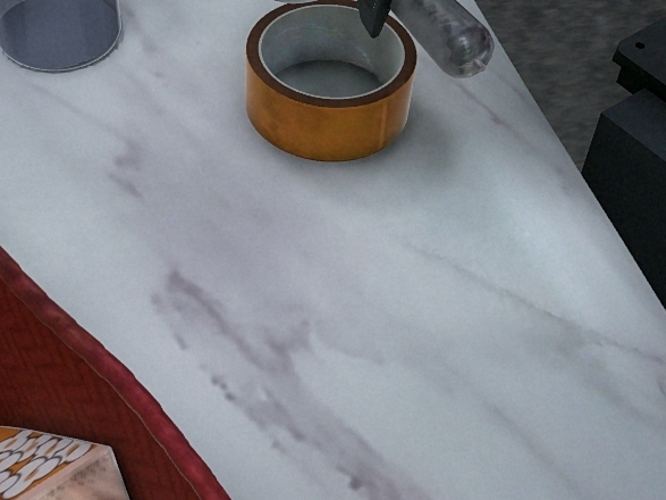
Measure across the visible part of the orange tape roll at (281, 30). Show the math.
Real size ≈ 9.3 cm
Edges: (245, 81), (412, 81)
Size in the image = 412 − 245 = 167 px
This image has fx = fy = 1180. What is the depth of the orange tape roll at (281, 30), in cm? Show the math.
Depth = focal length × real size ÷ size in the image = 1180 × 9.3 ÷ 167 = 65.7 cm
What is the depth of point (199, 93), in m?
0.696
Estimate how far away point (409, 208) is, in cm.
64.2
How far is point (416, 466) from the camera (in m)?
0.539
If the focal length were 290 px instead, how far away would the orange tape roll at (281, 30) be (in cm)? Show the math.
Depth = focal length × real size ÷ size in the image = 290 × 9.3 ÷ 167 = 16.1 cm
